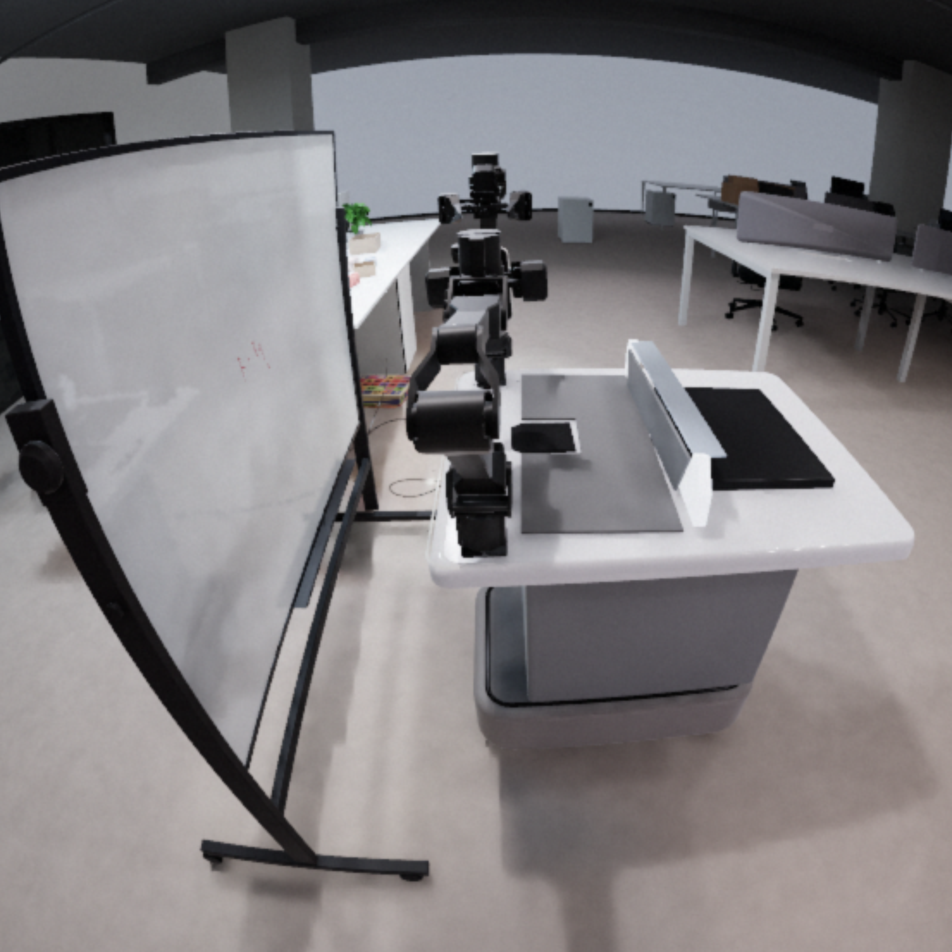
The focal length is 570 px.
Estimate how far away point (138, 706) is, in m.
1.343
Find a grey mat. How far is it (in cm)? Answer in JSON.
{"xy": [599, 486], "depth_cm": 93.1}
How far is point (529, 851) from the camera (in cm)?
111.5
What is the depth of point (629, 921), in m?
0.975
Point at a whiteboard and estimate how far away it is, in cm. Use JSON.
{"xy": [197, 426], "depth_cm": 70.7}
